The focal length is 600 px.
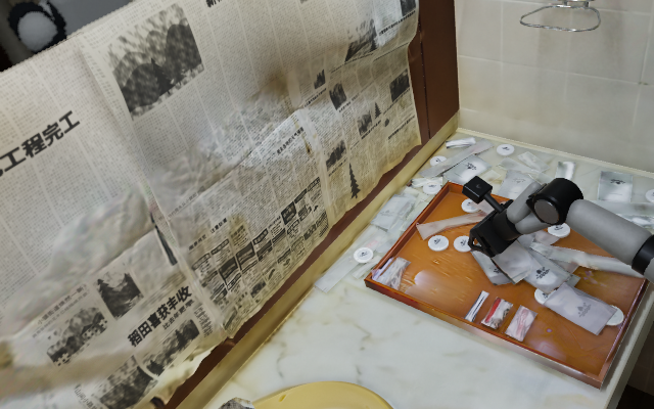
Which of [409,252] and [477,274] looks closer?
[477,274]

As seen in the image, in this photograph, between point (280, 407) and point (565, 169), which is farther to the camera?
point (565, 169)

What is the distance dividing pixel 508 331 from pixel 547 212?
0.799 ft

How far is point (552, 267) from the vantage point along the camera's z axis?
118.0 centimetres

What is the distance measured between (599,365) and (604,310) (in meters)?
0.114

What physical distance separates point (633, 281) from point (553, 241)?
167 mm

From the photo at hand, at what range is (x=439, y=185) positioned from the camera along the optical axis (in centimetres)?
144.1

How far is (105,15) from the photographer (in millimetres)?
743

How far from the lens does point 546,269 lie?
1.179m

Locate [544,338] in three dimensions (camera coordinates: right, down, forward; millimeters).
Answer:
(388, 240, 1077)

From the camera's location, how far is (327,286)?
1.264m

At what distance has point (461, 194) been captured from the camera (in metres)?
1.409

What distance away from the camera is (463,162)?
149.2cm

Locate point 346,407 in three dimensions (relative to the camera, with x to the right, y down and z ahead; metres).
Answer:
(0.034, 0.345, 1.025)

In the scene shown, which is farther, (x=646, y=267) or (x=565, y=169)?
(x=565, y=169)

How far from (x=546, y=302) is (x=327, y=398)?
0.444 meters

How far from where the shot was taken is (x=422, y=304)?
3.805 ft
